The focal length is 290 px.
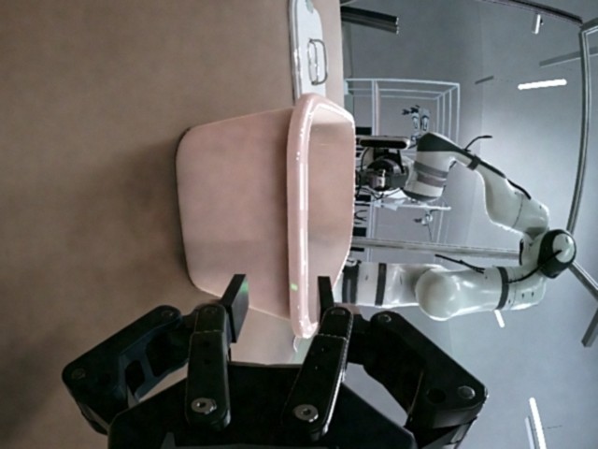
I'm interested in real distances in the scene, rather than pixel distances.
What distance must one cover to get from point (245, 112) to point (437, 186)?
20.66 inches

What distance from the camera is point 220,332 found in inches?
3.71

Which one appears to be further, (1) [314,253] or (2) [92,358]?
(1) [314,253]

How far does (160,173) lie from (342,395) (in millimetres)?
249

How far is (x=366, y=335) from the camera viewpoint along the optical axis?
106 millimetres

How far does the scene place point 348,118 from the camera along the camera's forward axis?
395 millimetres

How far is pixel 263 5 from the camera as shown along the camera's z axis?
39.4cm

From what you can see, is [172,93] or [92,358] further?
[172,93]

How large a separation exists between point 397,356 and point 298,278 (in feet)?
0.409

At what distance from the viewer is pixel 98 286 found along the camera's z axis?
0.618 ft

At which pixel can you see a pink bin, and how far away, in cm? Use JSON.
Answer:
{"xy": [286, 235], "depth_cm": 23.3}

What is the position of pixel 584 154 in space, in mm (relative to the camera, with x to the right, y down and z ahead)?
(1346, -328, 865)

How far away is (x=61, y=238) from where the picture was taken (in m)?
0.155

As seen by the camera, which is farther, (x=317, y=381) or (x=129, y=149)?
(x=129, y=149)

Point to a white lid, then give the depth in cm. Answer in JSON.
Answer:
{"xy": [313, 79], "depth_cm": 64.7}

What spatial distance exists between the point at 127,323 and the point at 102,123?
0.557ft

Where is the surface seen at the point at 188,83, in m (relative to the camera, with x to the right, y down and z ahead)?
(-0.118, -0.149, 0.268)

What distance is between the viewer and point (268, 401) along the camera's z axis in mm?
70

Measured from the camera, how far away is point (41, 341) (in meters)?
0.133
